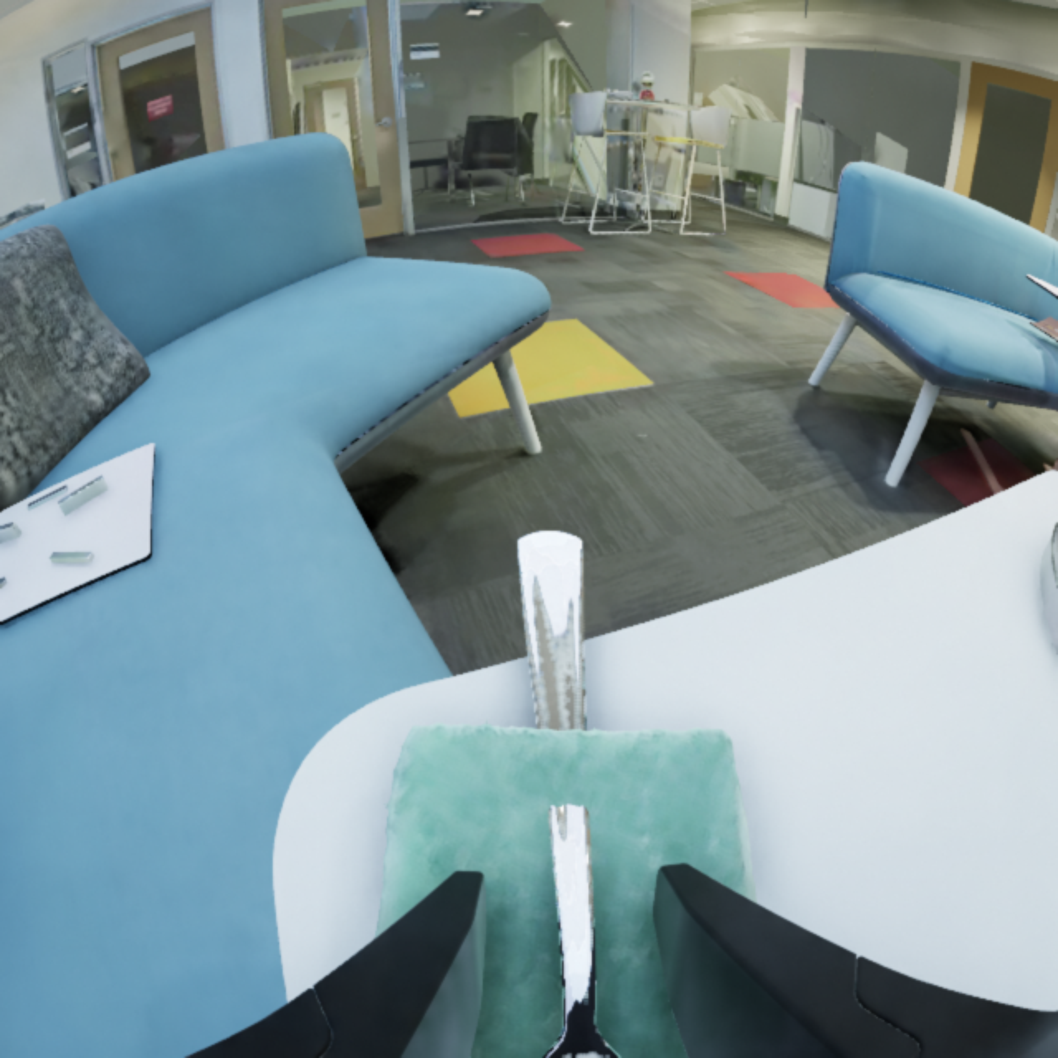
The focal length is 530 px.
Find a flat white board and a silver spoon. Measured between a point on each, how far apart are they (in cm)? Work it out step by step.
Flat white board: at (55, 538), depth ≈ 37.5 cm
Silver spoon: at (562, 584), depth ≈ 12.6 cm
Offset in the image plane ≈ 47.4 cm
Depth offset = 37.5 − 12.6 = 24.9 cm
Distance = √(offset in the image plane² + depth offset²) = √(47.4² + 24.9²) = 53.5 cm
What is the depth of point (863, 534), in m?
1.05
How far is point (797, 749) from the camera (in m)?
0.10
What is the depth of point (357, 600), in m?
0.37
